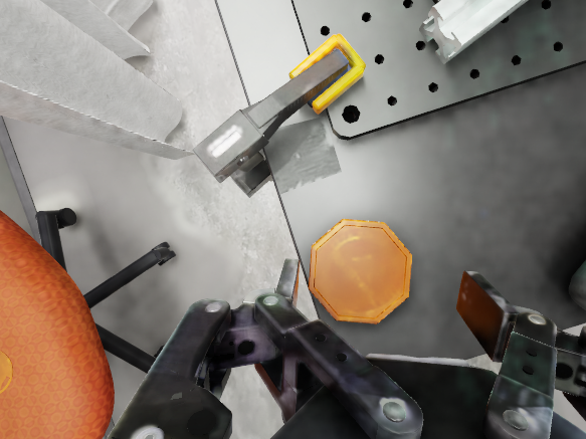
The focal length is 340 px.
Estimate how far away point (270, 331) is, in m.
0.11
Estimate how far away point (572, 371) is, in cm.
11.1
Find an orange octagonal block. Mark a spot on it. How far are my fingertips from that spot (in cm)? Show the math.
Where the fingertips would meet: pixel (375, 275), depth: about 17.3 cm
Orange octagonal block: pixel (345, 280), depth: about 21.0 cm
Forward = object depth - fingertip depth = 21.0 - 17.3 = 3.7 cm
Right of the fingertips: about -1.2 cm
Down from the fingertips: about 1.1 cm
Total distance = sqrt(forward^2 + right^2 + down^2) = sqrt(3.7^2 + (-1.2)^2 + 1.1^2) = 4.0 cm
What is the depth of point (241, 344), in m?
0.11
